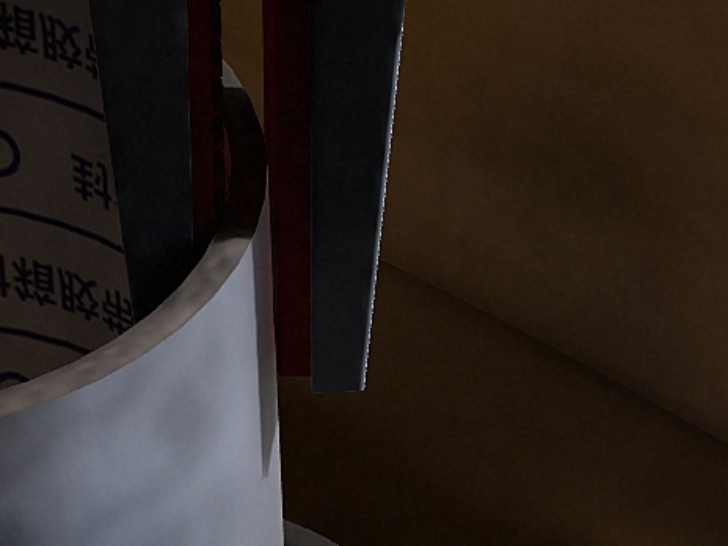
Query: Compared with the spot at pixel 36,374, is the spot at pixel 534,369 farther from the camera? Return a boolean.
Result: true
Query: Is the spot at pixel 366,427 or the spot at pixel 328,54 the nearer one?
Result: spot at pixel 328,54
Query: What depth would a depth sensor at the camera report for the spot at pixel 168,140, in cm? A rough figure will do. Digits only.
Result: 36
